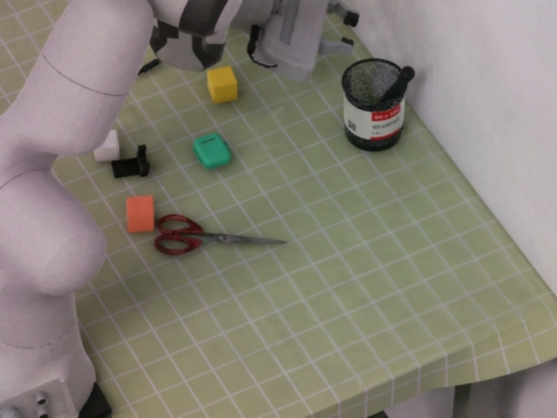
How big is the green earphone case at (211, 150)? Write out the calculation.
Actual size ≈ 4.5 cm
Opposite edges: (196, 156), (227, 145)
Apparent size = sqrt((227 - 196)^2 + (156 - 145)^2) = 33 px
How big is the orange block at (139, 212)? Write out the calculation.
Actual size ≈ 4.7 cm
Opposite edges: (139, 196), (141, 231)
Apparent size = sqrt((141 - 139)^2 + (231 - 196)^2) = 35 px
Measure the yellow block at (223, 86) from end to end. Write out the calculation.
Actual size ≈ 4.8 cm
Opposite edges: (219, 68), (226, 101)
Apparent size = sqrt((226 - 219)^2 + (101 - 68)^2) = 34 px
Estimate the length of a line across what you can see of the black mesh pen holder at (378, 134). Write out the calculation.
Actual size ≈ 12.7 cm
Opposite edges: (374, 58), (374, 151)
Apparent size = 151 - 58 = 93 px
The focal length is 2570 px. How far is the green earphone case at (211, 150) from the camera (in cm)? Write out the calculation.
Distance = focal length * actual size / apparent size = 2570 * 4.5 / 33 = 350.5 cm
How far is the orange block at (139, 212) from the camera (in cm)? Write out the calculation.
Distance = focal length * actual size / apparent size = 2570 * 4.7 / 35 = 345.1 cm
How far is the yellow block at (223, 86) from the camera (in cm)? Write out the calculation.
Distance = focal length * actual size / apparent size = 2570 * 4.8 / 34 = 362.8 cm
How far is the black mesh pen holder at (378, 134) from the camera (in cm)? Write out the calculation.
Distance = focal length * actual size / apparent size = 2570 * 12.7 / 93 = 351.0 cm
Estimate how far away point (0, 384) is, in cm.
312.2
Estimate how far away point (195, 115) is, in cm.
356.7
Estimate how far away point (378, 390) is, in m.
3.273
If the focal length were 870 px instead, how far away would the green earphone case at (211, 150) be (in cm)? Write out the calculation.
Distance = focal length * actual size / apparent size = 870 * 4.5 / 33 = 118.6 cm
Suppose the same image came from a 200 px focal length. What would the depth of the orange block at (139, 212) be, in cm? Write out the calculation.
Distance = focal length * actual size / apparent size = 200 * 4.7 / 35 = 26.9 cm
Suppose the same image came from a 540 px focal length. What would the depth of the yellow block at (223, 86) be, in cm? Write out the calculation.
Distance = focal length * actual size / apparent size = 540 * 4.8 / 34 = 76.2 cm
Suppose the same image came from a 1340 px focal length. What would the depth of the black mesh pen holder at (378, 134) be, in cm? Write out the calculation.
Distance = focal length * actual size / apparent size = 1340 * 12.7 / 93 = 183.0 cm
